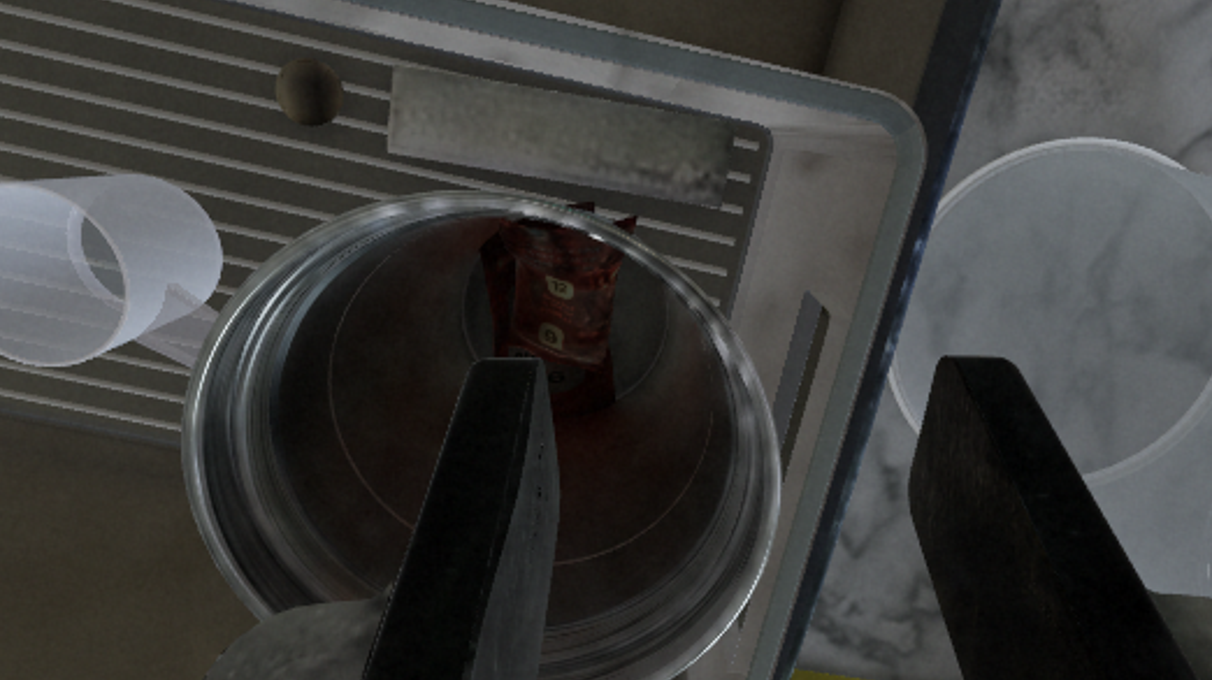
grip width for the grey block at (428, 126) (mm): 24
max dimension of the grey block at (428, 126) (mm): 94
est. distance the grey block at (428, 126) to the white plastic scoop at (5, 233) (mm): 117
